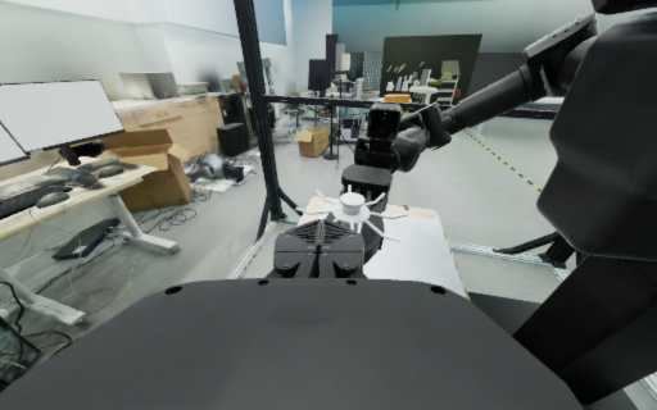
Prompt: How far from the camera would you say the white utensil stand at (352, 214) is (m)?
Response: 0.214 meters

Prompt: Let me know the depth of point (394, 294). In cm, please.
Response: 5.4 centimeters

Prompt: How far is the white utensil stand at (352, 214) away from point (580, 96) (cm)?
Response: 49.8 centimeters

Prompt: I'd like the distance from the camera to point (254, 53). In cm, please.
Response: 126.6 centimeters

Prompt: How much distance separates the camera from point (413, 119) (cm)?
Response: 63.2 centimeters

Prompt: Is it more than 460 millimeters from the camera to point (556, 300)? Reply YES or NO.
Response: YES

